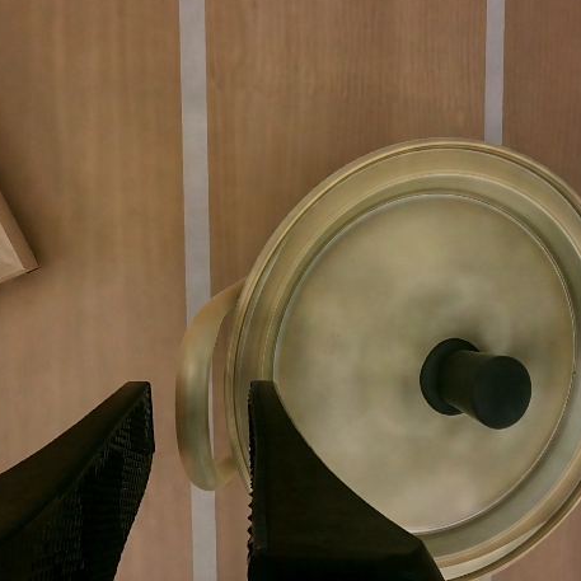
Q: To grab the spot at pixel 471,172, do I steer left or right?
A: right
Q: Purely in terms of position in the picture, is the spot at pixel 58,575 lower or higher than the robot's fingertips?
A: lower
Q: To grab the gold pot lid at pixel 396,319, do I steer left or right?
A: right
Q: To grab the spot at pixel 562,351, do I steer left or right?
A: right
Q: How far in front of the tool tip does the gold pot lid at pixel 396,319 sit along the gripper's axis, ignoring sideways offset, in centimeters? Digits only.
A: 3.8
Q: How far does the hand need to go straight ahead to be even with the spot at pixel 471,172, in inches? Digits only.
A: 2.4
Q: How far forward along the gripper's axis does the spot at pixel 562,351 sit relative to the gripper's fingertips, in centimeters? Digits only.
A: 5.8
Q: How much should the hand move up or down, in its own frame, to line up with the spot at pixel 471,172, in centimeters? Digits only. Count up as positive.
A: 5.8
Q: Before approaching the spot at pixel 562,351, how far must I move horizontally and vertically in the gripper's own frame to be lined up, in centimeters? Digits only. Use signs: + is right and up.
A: (13.7, -1.3)
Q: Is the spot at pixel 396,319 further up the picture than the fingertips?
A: yes
